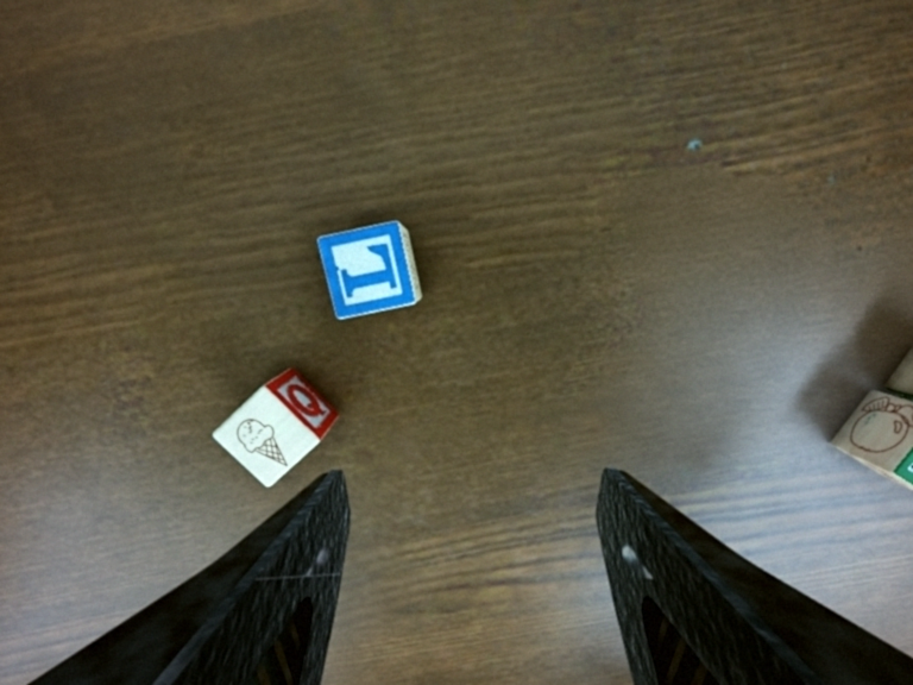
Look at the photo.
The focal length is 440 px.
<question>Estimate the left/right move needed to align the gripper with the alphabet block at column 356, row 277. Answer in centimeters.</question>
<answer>4.0 cm to the left.</answer>
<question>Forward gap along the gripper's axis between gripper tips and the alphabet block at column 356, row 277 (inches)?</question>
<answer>~3.1 in.</answer>
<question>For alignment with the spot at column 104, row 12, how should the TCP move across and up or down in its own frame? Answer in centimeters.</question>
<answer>14.1 cm to the left, 11.0 cm up.</answer>
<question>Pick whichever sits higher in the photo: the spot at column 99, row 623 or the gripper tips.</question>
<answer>The gripper tips.</answer>
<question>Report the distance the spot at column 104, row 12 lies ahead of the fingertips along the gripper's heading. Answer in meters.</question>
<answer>~0.136 m.</answer>
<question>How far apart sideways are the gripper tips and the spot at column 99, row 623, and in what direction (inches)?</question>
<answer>7.1 in to the left.</answer>
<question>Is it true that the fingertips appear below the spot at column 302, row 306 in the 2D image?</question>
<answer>Yes.</answer>
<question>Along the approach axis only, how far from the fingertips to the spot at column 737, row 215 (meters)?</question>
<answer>~0.119 m.</answer>
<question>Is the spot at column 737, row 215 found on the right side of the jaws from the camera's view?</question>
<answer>Yes.</answer>
